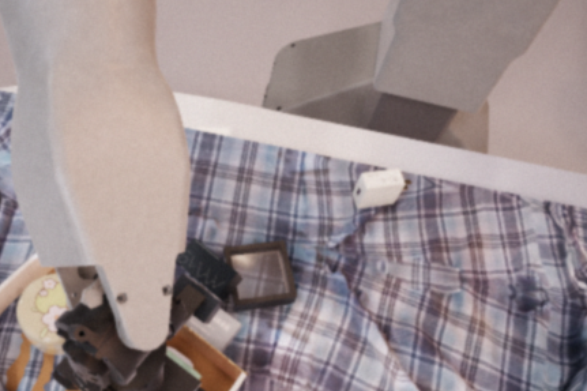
The true length of the small white block at (375, 187), not its pixel size, is 70mm.
The camera sees the small white block at (375, 187) at a depth of 743mm.
